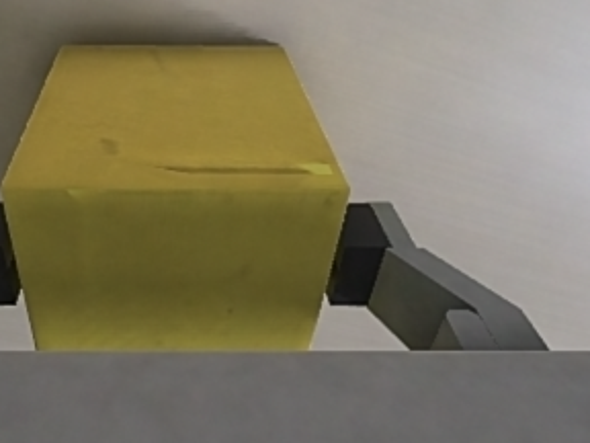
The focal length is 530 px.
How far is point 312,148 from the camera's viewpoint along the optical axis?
101mm

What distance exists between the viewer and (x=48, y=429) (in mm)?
62

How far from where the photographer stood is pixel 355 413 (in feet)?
0.24

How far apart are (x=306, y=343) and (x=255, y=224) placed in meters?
0.04

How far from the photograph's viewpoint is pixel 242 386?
0.238ft

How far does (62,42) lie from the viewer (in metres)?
0.12

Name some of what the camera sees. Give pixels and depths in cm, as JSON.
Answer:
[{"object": "yellow cube", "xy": [111, 193], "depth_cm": 8.3}]

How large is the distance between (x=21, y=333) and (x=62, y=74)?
0.12 m

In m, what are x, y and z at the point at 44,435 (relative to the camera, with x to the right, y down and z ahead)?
(-0.031, 0.026, 0.062)

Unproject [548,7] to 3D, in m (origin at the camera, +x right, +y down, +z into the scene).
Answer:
(0.061, -0.056, 0.149)

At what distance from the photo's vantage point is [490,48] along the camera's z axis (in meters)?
0.15

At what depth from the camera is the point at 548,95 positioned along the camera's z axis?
167mm

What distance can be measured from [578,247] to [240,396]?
0.17 m

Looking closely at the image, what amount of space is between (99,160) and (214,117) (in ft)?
0.09

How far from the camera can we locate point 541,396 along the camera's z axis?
8.1cm
